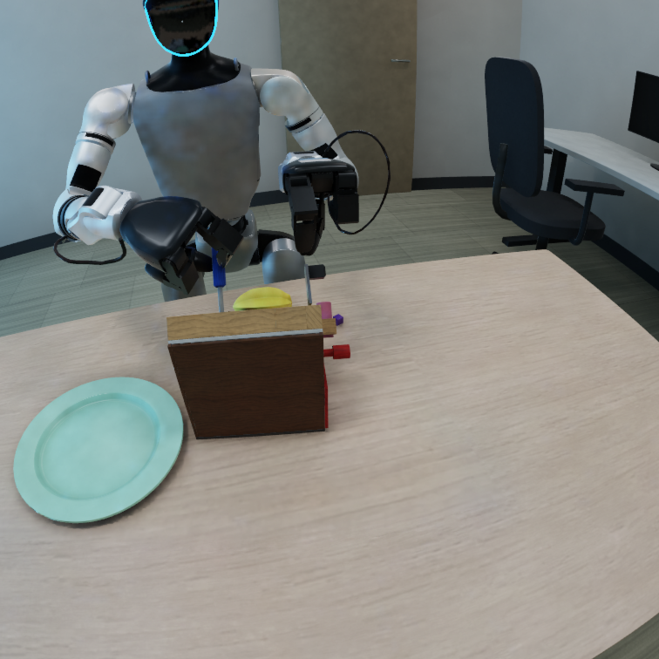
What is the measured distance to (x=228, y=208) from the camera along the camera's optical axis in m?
0.801

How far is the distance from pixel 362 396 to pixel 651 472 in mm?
423

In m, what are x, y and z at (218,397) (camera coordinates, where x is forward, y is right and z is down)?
(0.494, -0.127, 0.077)

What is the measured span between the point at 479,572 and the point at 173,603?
31.0cm

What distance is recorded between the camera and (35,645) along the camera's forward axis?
0.296 meters

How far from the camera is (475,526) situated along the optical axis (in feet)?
1.419

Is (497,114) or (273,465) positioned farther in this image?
(497,114)

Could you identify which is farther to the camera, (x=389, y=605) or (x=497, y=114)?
(x=497, y=114)

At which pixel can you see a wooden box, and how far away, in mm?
[281, 363], 475 mm

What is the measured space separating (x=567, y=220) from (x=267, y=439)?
171.3cm

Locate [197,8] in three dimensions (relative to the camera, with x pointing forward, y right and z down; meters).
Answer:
(0.507, -0.181, -0.467)

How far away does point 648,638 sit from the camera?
0.766 meters

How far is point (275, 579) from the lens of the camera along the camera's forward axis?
0.389 meters

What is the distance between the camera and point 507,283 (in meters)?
0.848

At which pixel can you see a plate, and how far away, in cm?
(106, 472), 47.9 cm

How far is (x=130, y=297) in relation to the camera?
6.959 ft

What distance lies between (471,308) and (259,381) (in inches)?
17.76

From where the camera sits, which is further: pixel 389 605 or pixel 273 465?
pixel 273 465

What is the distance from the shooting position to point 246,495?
47.0 centimetres
